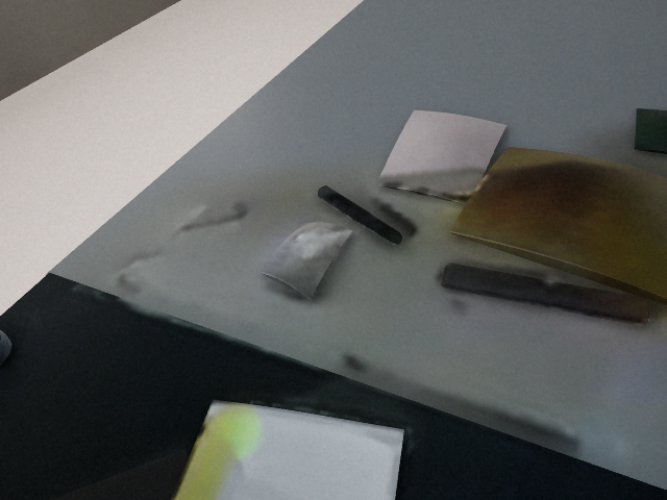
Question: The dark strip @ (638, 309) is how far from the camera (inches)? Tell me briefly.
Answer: The depth is 13.6 inches.

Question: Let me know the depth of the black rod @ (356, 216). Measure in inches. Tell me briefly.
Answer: 16.6 inches or so.

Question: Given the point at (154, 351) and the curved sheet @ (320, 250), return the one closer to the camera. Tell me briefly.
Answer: It looks like the point at (154, 351) is nearer.

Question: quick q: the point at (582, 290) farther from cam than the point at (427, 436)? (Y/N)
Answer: Y

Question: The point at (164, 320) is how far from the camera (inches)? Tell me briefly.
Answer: That's 13.9 inches.

